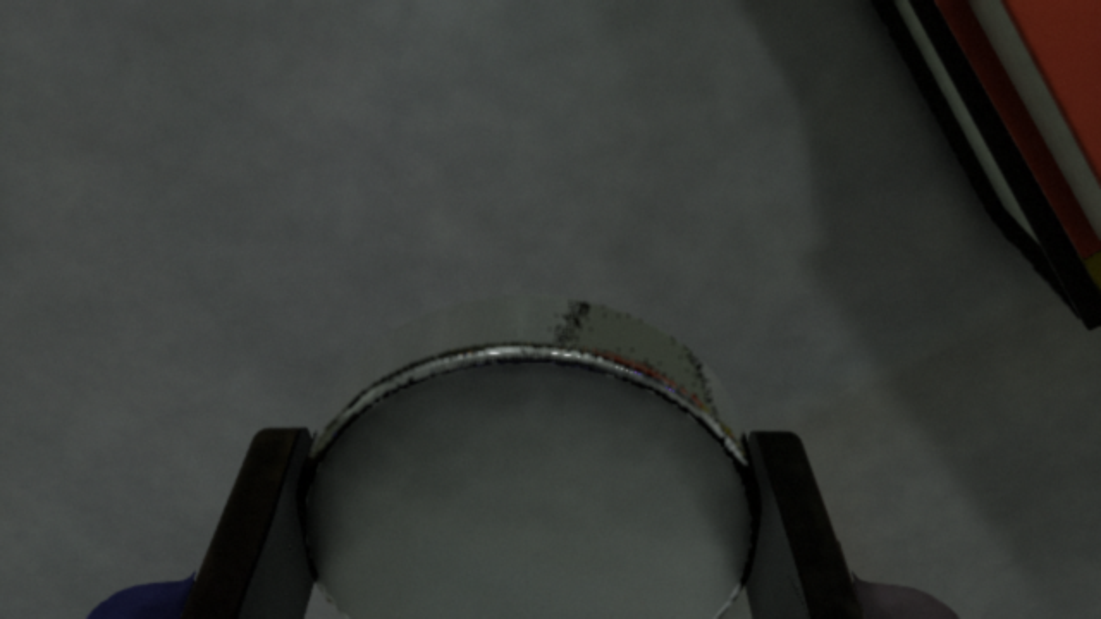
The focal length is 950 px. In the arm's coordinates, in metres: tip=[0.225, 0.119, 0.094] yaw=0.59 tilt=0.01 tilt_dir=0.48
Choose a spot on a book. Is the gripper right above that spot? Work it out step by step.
Book: pixel (957, 116)
Spot straight below the gripper: (533, 164)
Offset right in the picture ≈ 0.099 m
Offset up in the picture ≈ 0.015 m
Picture right, in the arm's axes = (cos(yaw), sin(yaw)) = (cos(0.59), sin(0.59)) = (0.831, 0.556)
Picture up, in the arm's axes = (-sin(yaw), cos(yaw)) = (-0.556, 0.831)
Move = offset right × picture right + offset up × picture up = 0.099 × (0.831, 0.556) + 0.015 × (-0.556, 0.831) = (0.074, 0.068) m
Target = tip + move = (0.225, 0.119) + (0.074, 0.068) = (0.299, 0.187) m
Distance to move = √(0.074² + 0.068²) = 0.100 m
Lined up (within 0.02 m)? 0.100 ≥ 0.02, so no
